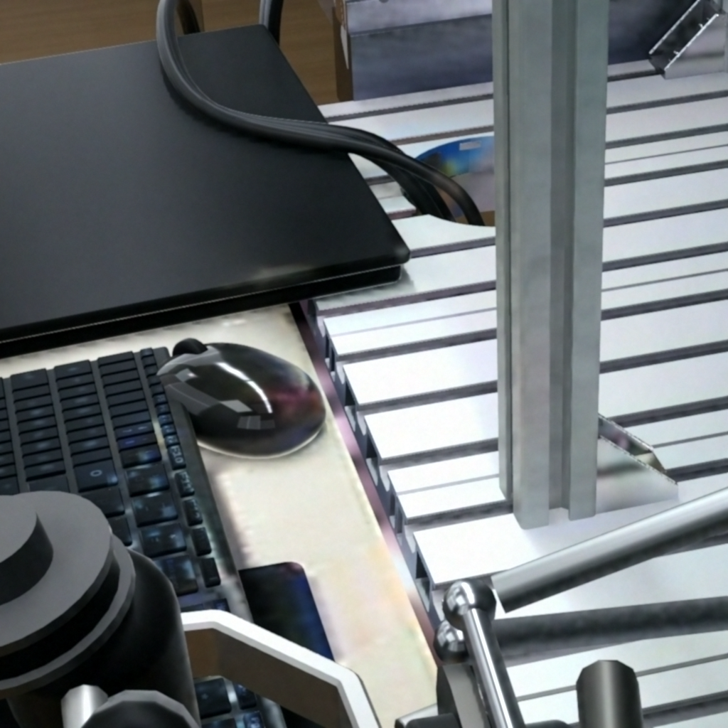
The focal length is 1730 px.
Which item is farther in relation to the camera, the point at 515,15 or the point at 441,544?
the point at 441,544

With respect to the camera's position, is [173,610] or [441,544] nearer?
[173,610]

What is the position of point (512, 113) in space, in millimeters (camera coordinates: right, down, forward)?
(48, -81, 557)

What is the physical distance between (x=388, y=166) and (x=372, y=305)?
105 millimetres

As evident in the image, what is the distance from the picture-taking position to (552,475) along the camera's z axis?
0.650 metres

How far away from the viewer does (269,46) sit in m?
0.997

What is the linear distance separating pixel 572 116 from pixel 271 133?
341mm

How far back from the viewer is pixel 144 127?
91.3cm

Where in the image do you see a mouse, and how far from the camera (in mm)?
[229,377], 692 mm

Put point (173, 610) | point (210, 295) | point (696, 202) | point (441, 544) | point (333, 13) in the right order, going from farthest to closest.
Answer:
point (333, 13) > point (696, 202) > point (210, 295) > point (441, 544) > point (173, 610)

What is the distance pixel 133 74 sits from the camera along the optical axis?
0.972 metres

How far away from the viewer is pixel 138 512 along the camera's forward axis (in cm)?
63.5

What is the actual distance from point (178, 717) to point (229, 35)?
78.2cm

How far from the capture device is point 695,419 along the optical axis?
2.310 feet

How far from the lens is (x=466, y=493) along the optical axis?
67.0 cm

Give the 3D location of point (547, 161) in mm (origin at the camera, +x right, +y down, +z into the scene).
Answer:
(60, -66, 562)

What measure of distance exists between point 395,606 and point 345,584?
0.073ft

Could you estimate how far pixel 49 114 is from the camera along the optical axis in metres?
0.932
